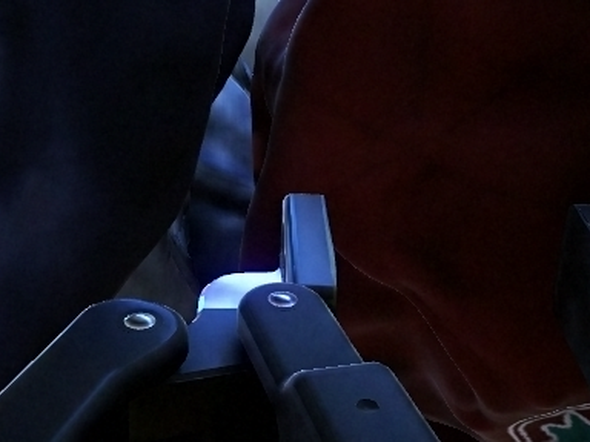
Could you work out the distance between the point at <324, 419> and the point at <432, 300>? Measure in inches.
roughly 4.0 in
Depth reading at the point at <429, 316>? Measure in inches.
It's roughly 7.8 in from the lens.
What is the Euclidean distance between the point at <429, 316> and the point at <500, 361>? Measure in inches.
Approximately 0.7 in.
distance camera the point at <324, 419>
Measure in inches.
3.7 in, roughly.
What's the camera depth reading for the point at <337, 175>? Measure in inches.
Its depth is about 7.1 in.
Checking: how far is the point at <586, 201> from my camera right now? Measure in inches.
About 7.5 in.
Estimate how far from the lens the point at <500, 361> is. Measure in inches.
7.6 in, roughly.
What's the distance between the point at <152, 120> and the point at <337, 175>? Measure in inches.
Around 1.5 in, point to point.
